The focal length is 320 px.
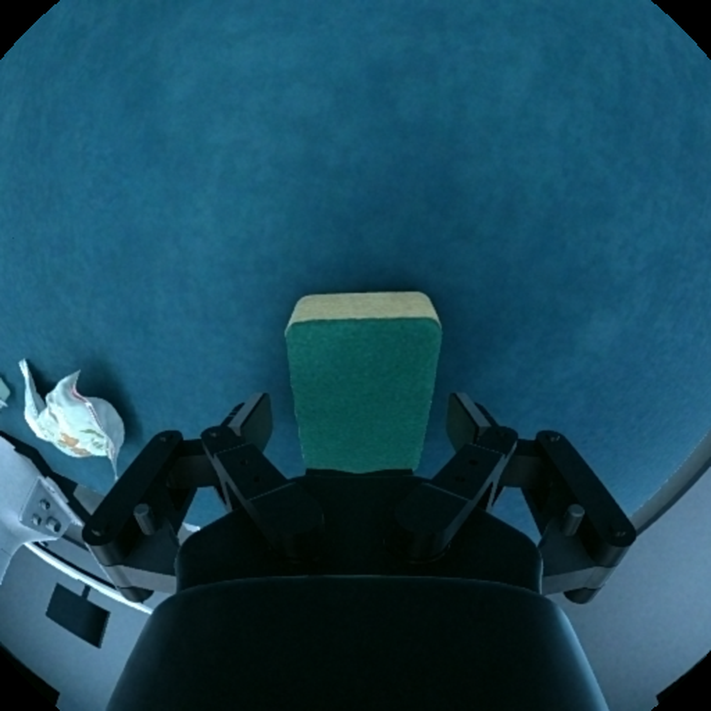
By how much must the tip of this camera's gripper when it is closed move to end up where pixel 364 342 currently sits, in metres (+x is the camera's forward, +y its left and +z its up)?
(-0.024, -0.002, 0.031)

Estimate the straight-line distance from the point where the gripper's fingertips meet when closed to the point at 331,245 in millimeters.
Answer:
78

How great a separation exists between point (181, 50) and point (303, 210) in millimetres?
106

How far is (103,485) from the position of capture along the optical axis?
0.942 feet

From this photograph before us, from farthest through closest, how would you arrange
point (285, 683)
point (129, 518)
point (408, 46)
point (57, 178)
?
point (57, 178) > point (408, 46) > point (129, 518) > point (285, 683)

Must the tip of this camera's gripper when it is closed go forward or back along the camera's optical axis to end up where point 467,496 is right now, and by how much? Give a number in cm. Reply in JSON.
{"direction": "back", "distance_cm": 8.9}

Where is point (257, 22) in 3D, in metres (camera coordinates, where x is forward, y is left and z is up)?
(0.078, 0.042, 0.143)

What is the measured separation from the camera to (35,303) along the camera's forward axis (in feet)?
0.496

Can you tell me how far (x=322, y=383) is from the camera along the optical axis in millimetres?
143

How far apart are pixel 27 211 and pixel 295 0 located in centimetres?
20.4

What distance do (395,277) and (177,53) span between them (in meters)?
0.157

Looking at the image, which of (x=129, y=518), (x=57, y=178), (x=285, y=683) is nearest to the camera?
(x=285, y=683)

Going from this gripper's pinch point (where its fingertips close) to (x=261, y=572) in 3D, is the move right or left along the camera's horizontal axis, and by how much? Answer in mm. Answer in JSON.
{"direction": "left", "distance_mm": 20}

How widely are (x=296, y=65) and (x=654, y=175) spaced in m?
0.195

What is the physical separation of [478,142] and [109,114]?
7.17 inches

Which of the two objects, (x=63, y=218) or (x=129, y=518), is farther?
(x=63, y=218)

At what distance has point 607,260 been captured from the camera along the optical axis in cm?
13.4

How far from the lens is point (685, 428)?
0.732ft

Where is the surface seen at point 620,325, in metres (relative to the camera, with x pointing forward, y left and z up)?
(0.157, -0.172, 0.019)

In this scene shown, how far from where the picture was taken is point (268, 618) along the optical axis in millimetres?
22

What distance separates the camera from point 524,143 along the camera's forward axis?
0.107 metres

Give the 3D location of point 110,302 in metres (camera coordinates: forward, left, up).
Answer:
(0.154, 0.151, 0.033)

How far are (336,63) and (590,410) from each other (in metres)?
0.272

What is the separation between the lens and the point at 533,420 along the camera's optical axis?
0.661 ft

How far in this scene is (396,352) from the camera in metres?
0.132

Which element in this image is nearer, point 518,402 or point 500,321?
point 500,321

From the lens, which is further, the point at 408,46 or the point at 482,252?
the point at 482,252
